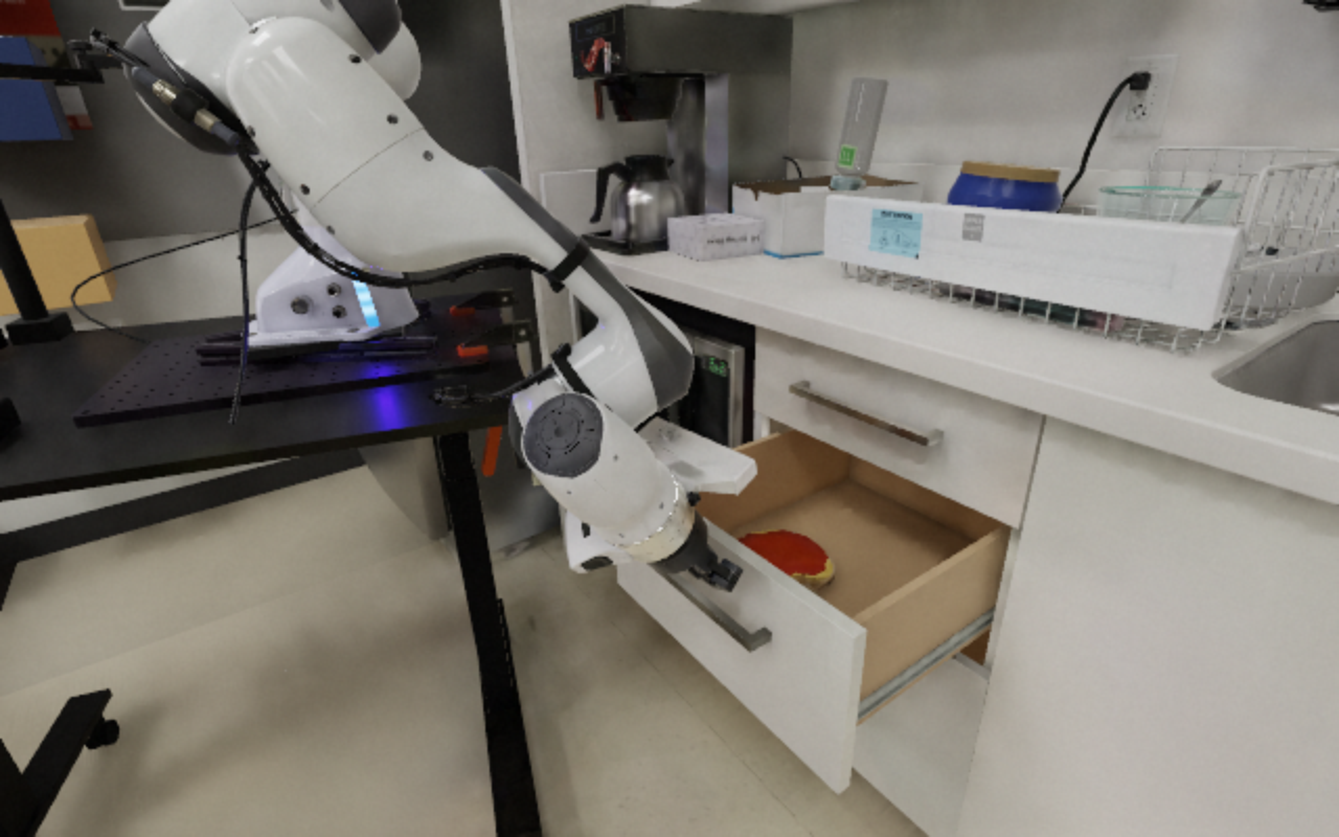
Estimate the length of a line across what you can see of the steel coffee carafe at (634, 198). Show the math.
Real size ≈ 18.7 cm
Opposite edges: (596, 198), (684, 198)
Apparent size = 684 − 596 = 88 px
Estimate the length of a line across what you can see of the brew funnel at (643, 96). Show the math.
Real size ≈ 17.8 cm
Opposite edges: (594, 99), (681, 95)
Apparent size = √((681 − 594)² + (99 − 95)²) = 87 px
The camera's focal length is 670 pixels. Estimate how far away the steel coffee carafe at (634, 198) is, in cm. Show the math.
Depth = focal length × real size / apparent size = 670 × 18.7 / 88 = 142.4 cm
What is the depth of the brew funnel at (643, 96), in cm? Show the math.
Depth = focal length × real size / apparent size = 670 × 17.8 / 87 = 137.1 cm
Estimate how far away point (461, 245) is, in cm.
52.2
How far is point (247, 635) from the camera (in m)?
1.63
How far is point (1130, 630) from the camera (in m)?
0.70
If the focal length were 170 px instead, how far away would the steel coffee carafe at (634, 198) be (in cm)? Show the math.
Depth = focal length × real size / apparent size = 170 × 18.7 / 88 = 36.1 cm
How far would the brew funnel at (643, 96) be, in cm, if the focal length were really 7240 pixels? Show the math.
Depth = focal length × real size / apparent size = 7240 × 17.8 / 87 = 1481.3 cm
